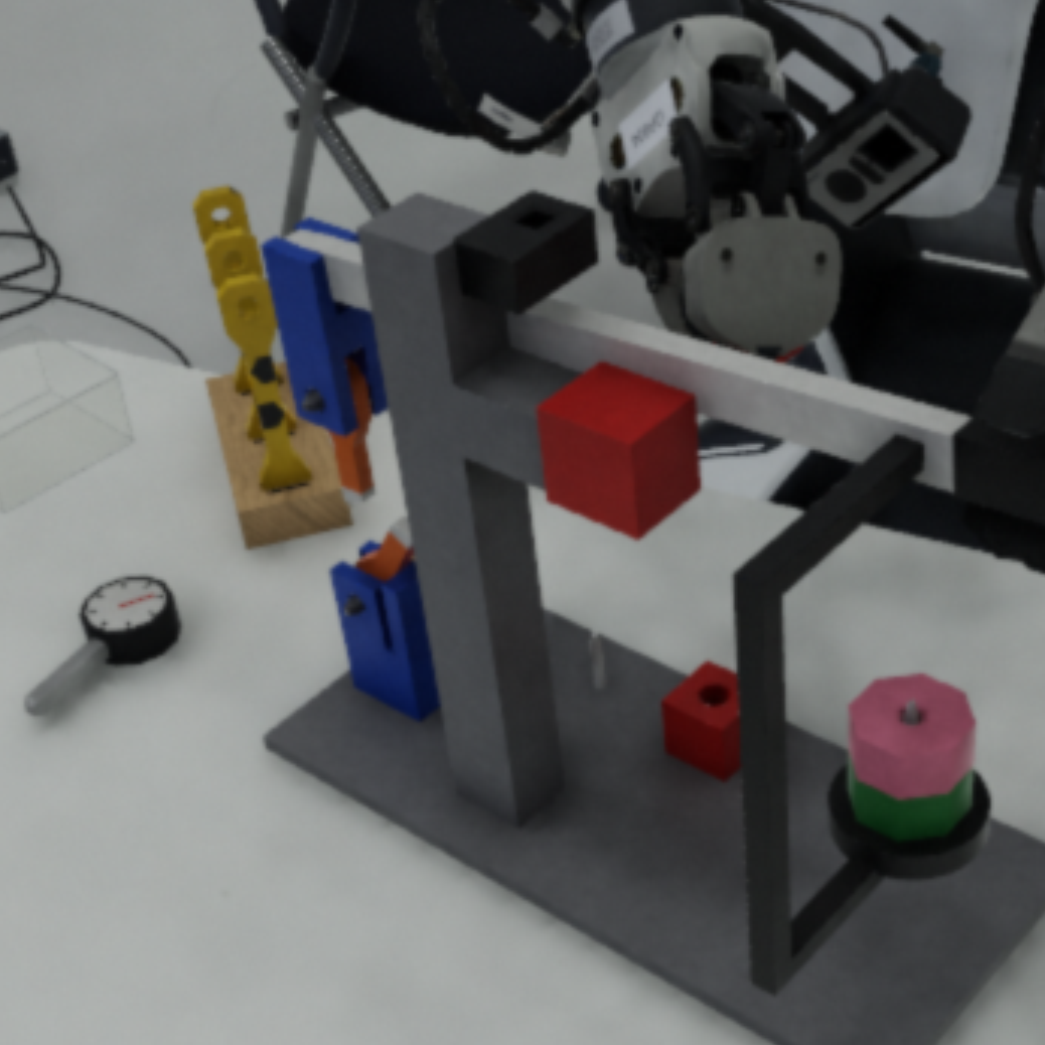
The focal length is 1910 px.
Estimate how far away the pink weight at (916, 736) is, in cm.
63.7
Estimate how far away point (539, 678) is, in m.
0.760
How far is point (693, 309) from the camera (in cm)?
64.6
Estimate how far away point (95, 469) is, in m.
1.049
